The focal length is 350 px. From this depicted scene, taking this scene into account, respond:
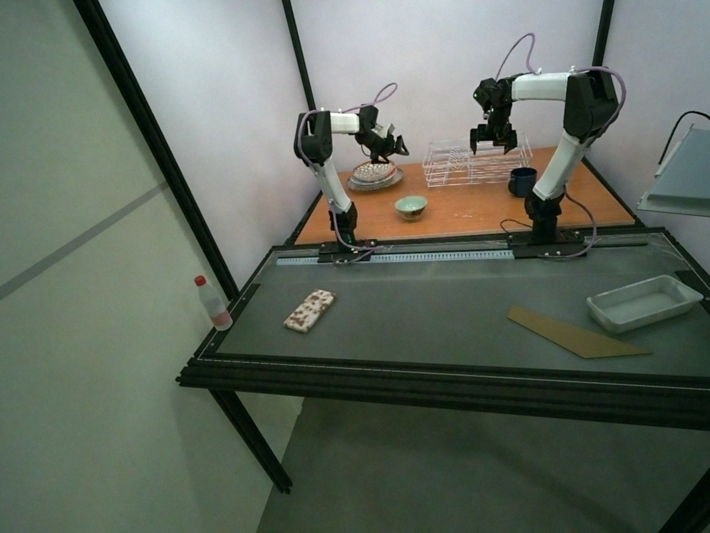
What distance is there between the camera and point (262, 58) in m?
1.307

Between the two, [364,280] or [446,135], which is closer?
[364,280]

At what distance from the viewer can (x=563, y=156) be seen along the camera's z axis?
0.856m

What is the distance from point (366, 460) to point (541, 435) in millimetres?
670

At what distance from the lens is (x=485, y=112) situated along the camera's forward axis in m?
1.087

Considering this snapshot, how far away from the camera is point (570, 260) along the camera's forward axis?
96.0 cm

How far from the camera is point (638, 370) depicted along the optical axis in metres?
0.669

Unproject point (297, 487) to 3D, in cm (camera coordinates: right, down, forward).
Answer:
(-22.1, 84.4, 134.2)

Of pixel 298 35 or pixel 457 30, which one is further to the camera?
pixel 298 35

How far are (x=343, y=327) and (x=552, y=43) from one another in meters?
1.404

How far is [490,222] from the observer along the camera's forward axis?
1.186 meters

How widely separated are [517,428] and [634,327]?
80.3 centimetres

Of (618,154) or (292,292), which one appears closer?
(292,292)

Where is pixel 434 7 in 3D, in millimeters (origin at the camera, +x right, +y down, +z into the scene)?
(318, -1033, 1402)

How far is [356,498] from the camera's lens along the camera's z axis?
127.2 cm

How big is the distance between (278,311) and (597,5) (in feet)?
5.210

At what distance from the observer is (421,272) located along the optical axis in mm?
1042
